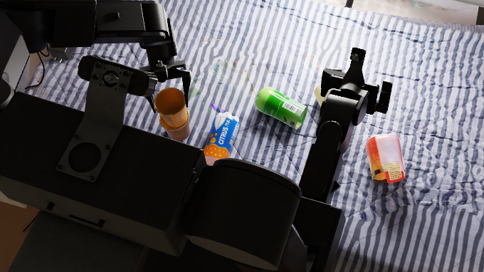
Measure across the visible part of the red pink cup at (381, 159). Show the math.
Physical size ≈ 8.2 cm
Edges: (368, 162), (402, 155)
Size in the image = sqrt((402 - 368)^2 + (162 - 155)^2) = 35 px
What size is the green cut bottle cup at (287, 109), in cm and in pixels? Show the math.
Physical size ≈ 13.2 cm
Edges: (258, 95), (304, 118)
Size in the image = sqrt((304 - 258)^2 + (118 - 95)^2) = 51 px
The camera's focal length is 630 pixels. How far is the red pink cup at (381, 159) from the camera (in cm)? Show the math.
Distance from the camera = focal length * physical size / size in the image = 630 * 8.2 / 35 = 147.6 cm
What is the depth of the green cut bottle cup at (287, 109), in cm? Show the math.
Distance from the camera = focal length * physical size / size in the image = 630 * 13.2 / 51 = 163.1 cm
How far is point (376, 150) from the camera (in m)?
1.437
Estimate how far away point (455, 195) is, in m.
1.457
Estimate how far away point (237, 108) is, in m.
1.579
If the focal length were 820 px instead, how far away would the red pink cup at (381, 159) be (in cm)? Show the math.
Distance from the camera = focal length * physical size / size in the image = 820 * 8.2 / 35 = 192.1 cm
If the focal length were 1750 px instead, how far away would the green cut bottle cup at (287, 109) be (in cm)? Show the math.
Distance from the camera = focal length * physical size / size in the image = 1750 * 13.2 / 51 = 452.9 cm
